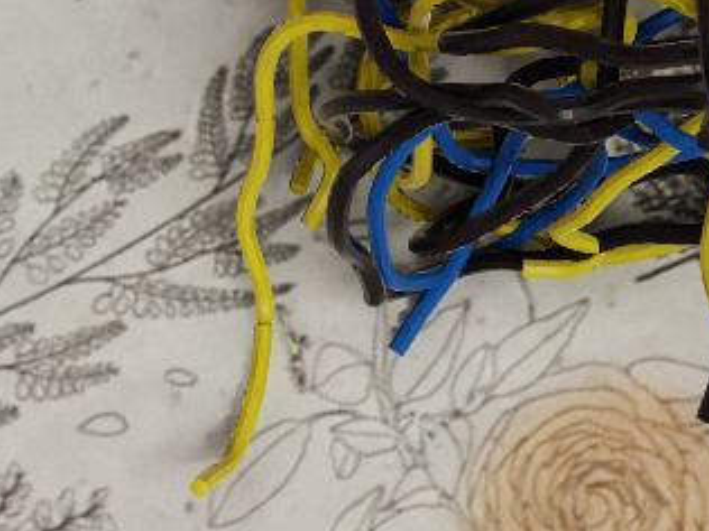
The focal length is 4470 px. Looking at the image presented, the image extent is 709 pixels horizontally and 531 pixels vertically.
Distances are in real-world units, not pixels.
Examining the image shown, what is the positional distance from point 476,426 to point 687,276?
38mm

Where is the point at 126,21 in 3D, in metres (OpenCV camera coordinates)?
(-0.034, -0.037, 0.668)

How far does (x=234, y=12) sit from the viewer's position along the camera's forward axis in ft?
2.19

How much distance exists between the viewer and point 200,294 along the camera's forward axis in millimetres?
661

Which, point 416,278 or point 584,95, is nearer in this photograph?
point 584,95

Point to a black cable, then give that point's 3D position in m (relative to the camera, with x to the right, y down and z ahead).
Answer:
(665, 86), at (0.041, -0.024, 0.592)

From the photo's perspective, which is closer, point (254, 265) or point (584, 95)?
point (584, 95)

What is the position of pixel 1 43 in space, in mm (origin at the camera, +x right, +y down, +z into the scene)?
(-53, -33, 668)

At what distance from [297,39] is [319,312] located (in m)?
0.04

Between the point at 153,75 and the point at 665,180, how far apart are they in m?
0.08

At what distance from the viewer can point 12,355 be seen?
2.166 ft

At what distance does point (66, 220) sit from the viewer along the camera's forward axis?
663mm

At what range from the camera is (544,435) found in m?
0.66

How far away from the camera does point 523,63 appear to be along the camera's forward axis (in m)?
0.67

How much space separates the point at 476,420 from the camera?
0.66m

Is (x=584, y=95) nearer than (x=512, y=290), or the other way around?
(x=584, y=95)

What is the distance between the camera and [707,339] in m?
0.66

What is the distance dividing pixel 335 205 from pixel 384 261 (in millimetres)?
31
